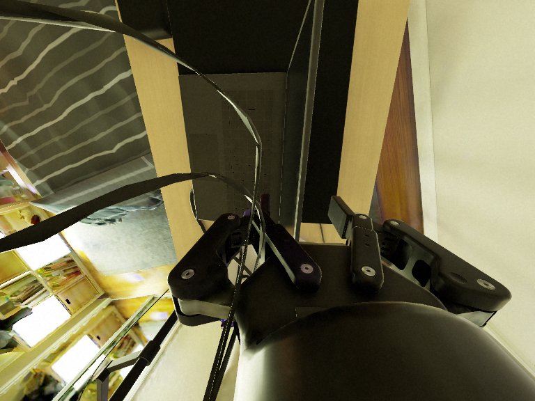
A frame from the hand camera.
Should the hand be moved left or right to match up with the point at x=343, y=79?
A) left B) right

B)

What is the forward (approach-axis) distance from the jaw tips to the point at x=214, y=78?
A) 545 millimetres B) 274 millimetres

B)

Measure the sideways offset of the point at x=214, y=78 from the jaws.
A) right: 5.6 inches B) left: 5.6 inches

B)

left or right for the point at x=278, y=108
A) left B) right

A)

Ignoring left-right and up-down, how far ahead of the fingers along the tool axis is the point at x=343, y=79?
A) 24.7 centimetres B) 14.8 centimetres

A)

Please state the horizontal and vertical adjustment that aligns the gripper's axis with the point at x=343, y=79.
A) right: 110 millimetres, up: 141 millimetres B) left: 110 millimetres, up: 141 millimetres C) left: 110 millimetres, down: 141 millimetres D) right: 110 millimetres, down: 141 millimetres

A)

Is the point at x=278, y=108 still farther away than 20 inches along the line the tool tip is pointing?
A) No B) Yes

A)

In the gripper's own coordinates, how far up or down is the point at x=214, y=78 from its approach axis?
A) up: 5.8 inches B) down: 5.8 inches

A)

